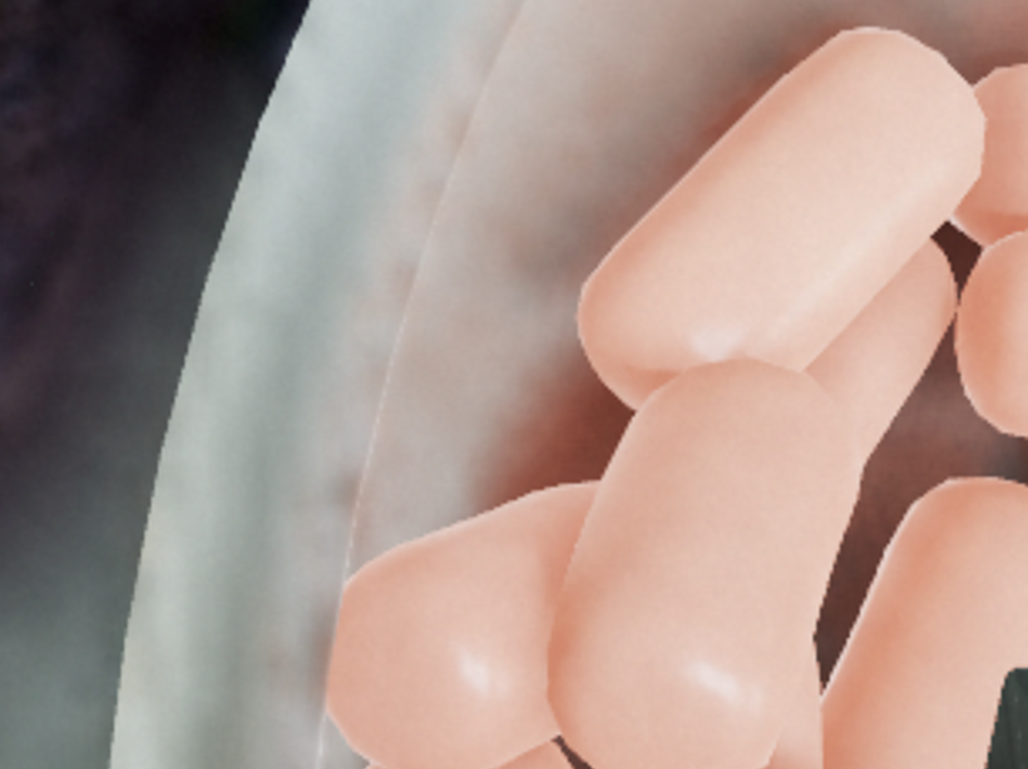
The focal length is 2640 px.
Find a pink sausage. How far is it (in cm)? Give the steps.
Pixel: (777, 203)
Endpoints: (618, 399), (950, 67)
Apparent size = √((950 − 618)² + (399 − 67)²) = 470 px
Real size ≈ 4.0 cm
Distance from the camera = focal length × real size ÷ apparent size = 2640 × 4.0 ÷ 470 = 22.5 cm
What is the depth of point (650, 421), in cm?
21.1
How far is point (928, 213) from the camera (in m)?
0.224
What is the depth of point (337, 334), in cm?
12.4
